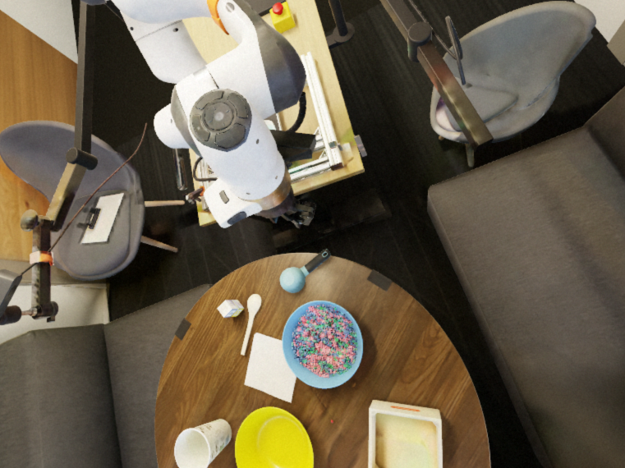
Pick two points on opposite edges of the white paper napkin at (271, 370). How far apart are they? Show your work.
Physical span ≈ 12.1 cm
Endpoints: (267, 393), (278, 340)
Apparent span = √((278 − 267)² + (393 − 340)²) = 54 px
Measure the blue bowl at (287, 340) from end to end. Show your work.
Physical span ≈ 17.6 cm
Endpoints: (322, 300), (322, 388)
Apparent span = 388 − 300 = 88 px
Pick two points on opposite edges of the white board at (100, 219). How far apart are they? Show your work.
Physical span ≈ 26.6 cm
Endpoints: (92, 243), (109, 195)
Apparent span = √((109 − 92)² + (243 − 195)²) = 51 px
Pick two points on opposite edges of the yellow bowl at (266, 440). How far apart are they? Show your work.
Physical span ≈ 16.5 cm
Endpoints: (234, 445), (311, 445)
Apparent span = 311 − 234 = 77 px
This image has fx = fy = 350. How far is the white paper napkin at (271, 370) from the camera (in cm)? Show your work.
Depth = focal length × physical span / apparent span = 350 × 12.1 / 54 = 78.4 cm
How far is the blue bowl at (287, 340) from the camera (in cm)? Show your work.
Depth = focal length × physical span / apparent span = 350 × 17.6 / 88 = 70.0 cm
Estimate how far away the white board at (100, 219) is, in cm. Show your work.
Depth = focal length × physical span / apparent span = 350 × 26.6 / 51 = 182.5 cm
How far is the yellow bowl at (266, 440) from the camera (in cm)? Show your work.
Depth = focal length × physical span / apparent span = 350 × 16.5 / 77 = 75.0 cm
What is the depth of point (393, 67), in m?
2.036
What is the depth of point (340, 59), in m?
2.169
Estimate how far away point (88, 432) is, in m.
1.552
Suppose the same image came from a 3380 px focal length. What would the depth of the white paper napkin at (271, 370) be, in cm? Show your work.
Depth = focal length × physical span / apparent span = 3380 × 12.1 / 54 = 757.4 cm
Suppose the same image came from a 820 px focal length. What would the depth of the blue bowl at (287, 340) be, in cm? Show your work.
Depth = focal length × physical span / apparent span = 820 × 17.6 / 88 = 164.0 cm
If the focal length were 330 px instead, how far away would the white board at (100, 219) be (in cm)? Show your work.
Depth = focal length × physical span / apparent span = 330 × 26.6 / 51 = 172.1 cm
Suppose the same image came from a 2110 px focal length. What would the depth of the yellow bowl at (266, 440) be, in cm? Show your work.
Depth = focal length × physical span / apparent span = 2110 × 16.5 / 77 = 452.1 cm
